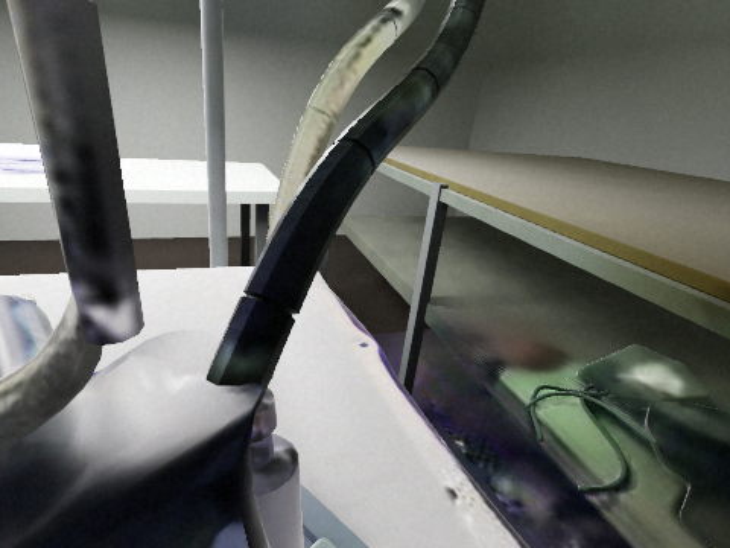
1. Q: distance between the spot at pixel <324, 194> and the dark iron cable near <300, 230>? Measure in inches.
0.4 in.
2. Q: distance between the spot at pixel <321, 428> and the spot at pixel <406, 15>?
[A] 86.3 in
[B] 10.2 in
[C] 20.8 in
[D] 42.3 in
B
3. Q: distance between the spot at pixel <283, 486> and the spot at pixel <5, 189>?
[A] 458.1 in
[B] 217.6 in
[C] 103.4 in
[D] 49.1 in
D
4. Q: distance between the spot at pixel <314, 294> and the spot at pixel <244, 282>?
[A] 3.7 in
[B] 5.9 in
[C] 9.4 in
A
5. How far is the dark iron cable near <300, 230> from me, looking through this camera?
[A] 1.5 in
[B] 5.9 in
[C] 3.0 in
C
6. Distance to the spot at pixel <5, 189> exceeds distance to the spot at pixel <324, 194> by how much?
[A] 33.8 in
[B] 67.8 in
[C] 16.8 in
A
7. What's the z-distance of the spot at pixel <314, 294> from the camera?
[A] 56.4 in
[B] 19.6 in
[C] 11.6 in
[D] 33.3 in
B
